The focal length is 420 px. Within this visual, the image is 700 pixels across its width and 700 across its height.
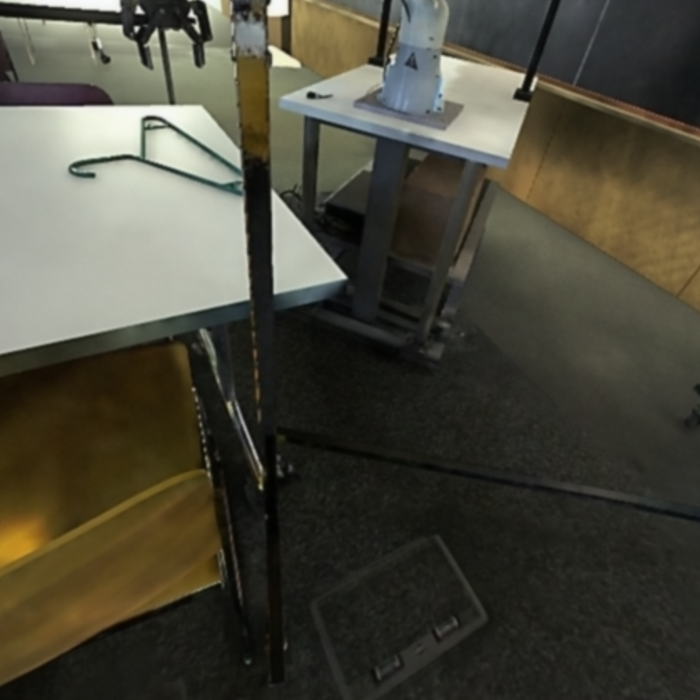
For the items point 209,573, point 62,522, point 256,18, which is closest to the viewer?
point 256,18

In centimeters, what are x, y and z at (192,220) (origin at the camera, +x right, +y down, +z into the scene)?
(-22.4, -19.1, 59.4)

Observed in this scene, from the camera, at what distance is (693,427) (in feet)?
4.54

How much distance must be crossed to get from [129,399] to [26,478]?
166mm

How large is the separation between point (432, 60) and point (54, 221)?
890mm

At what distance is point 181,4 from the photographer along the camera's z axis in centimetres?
69.1

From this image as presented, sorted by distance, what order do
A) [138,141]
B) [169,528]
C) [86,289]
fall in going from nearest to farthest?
[169,528], [86,289], [138,141]

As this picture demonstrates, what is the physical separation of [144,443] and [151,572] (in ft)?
0.95

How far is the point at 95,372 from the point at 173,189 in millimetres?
358

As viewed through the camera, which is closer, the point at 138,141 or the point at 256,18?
the point at 256,18

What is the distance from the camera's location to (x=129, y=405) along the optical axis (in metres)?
0.72

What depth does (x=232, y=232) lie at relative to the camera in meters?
0.58

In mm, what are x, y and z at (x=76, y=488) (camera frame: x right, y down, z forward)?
(-401, 197, 648)

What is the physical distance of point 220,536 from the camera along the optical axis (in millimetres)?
496

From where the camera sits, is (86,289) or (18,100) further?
(18,100)

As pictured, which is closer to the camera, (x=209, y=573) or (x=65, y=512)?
(x=209, y=573)

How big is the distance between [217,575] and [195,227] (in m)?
0.47

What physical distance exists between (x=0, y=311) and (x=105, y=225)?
0.18 metres

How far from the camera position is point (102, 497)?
2.105 ft

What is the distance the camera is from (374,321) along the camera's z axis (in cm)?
151.8

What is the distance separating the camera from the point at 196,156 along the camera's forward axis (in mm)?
753

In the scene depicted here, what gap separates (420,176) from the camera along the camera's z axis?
1248 millimetres

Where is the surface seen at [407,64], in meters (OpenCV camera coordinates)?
(0.142, -0.702, 0.960)
